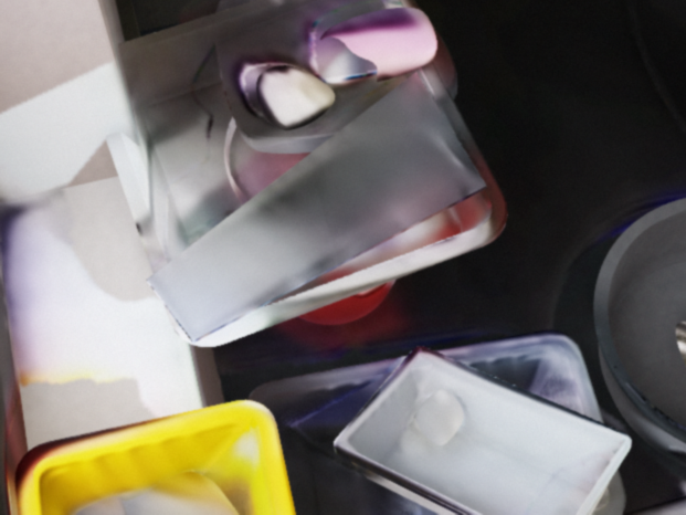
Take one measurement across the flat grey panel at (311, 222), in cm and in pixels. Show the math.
True size ~ 18.7 cm
Edges: (172, 315), (451, 129)
Size in the image = sqrt((451 - 172)**2 + (315 - 129)**2) = 335 px
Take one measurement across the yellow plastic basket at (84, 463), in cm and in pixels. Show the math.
True size ~ 12.3 cm
Edges: (22, 457), (283, 457)
Size in the image = 283 - 22 = 261 px
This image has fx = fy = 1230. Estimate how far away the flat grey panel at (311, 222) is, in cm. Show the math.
Depth = focal length * true size / size in the image = 1230 * 18.7 / 335 = 68.7 cm
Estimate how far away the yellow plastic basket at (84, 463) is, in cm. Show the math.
Depth = focal length * true size / size in the image = 1230 * 12.3 / 261 = 58.0 cm
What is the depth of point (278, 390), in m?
0.768
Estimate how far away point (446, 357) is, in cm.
77.3
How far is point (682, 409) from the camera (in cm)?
82.1
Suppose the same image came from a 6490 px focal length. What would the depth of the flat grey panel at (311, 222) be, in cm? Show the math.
Depth = focal length * true size / size in the image = 6490 * 18.7 / 335 = 362.3 cm
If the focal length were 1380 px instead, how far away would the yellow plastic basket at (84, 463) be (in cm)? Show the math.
Depth = focal length * true size / size in the image = 1380 * 12.3 / 261 = 65.0 cm
